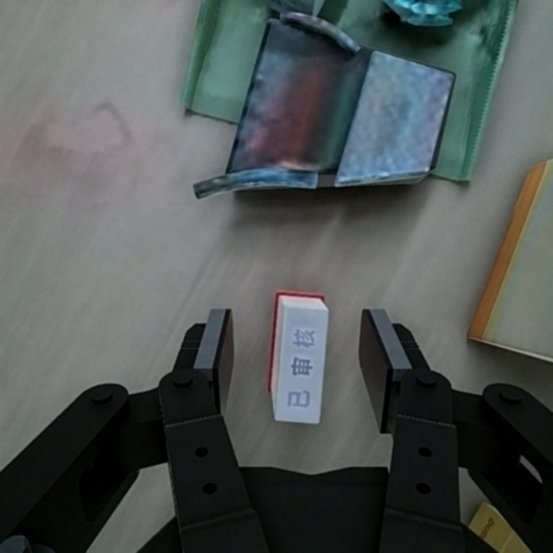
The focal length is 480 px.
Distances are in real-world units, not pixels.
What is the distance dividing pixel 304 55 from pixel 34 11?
0.119m

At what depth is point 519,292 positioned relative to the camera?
0.565 feet

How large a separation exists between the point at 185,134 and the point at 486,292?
140mm

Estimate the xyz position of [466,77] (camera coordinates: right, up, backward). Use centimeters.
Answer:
(7.8, 8.2, -19.9)

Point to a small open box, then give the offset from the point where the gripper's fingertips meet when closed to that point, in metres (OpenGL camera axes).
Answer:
(360, 113), offset (0.023, 0.079, -0.009)

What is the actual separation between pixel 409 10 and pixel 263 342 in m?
0.144

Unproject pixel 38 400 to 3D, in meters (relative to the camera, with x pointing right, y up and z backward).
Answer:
(-0.100, -0.052, -0.202)

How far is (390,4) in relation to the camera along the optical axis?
0.613 feet

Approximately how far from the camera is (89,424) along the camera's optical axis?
0.106m

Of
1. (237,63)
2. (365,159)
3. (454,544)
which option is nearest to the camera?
(454,544)

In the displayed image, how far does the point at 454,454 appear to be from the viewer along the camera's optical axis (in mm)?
92

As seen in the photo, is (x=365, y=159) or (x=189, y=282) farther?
(x=189, y=282)

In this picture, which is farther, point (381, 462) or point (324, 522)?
point (381, 462)

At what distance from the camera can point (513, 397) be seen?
113 mm

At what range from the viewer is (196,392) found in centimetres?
11.7

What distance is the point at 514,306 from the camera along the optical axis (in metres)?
0.172

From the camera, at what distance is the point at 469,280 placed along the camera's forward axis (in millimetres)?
202

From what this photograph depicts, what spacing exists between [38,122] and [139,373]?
0.114 meters
